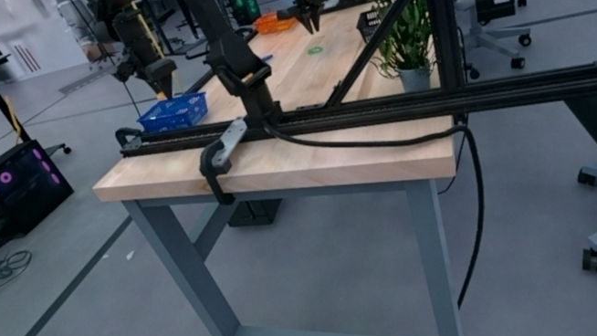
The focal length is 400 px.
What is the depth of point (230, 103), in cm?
105.3
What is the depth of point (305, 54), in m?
1.21
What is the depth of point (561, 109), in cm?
197.4
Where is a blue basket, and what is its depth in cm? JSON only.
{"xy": [147, 123], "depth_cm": 101.9}
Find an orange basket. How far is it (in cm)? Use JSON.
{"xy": [261, 24], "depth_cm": 154.5}
